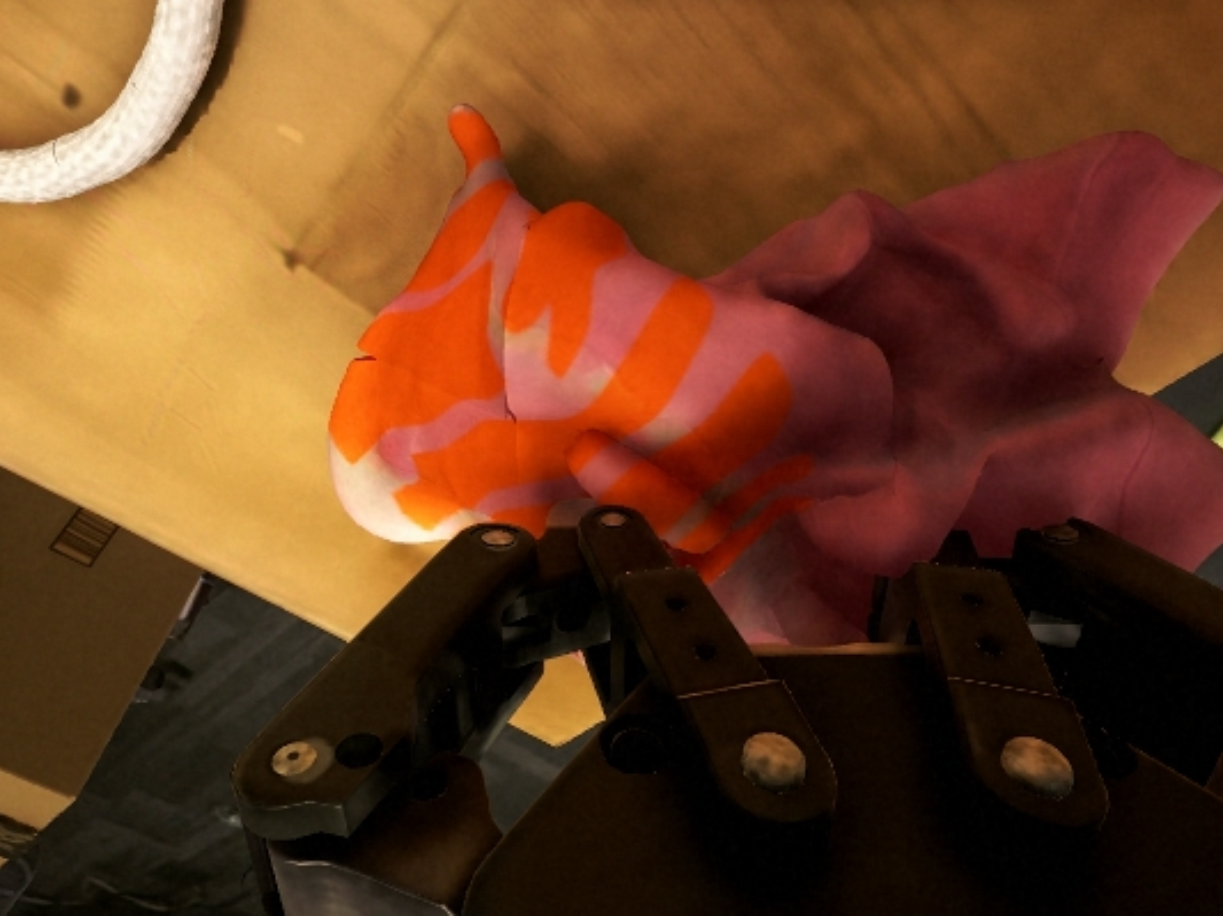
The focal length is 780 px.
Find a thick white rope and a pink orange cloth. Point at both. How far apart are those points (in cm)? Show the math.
Thick white rope: at (90, 161), depth ≈ 19.9 cm
Pink orange cloth: at (948, 301), depth ≈ 15.1 cm
Gap in the image plane ≈ 20.2 cm
Depth gap = 19.9 - 15.1 = 4.8 cm
Distance = √(gap in the image plane² + depth gap²) = √(20.2² + 4.8²) = 20.8 cm
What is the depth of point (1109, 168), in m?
0.157
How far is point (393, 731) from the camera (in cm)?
8.6
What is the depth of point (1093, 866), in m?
0.073
